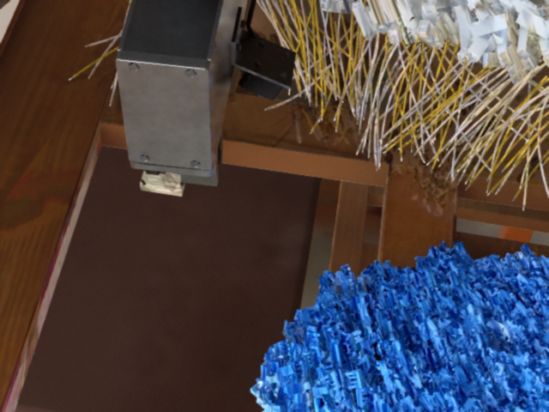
I need to know which of the surface at (410,139) and the surface at (293,58) is farther from the camera. surface at (410,139)
What's the z-distance of the surface at (153,180) from the camera? In cm, please. Number only. 70.2
Measure how far the surface at (153,180) and the surface at (449,321) are from each other. In cm, please. Number only. 21.4
